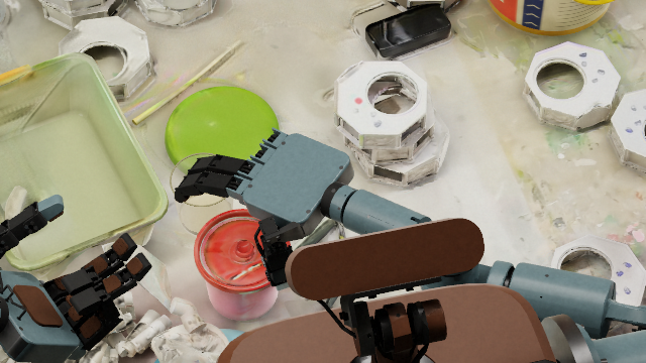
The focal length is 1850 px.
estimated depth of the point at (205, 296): 7.5 feet
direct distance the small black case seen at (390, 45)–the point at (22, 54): 1.6 feet
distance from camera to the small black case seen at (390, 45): 8.1 feet
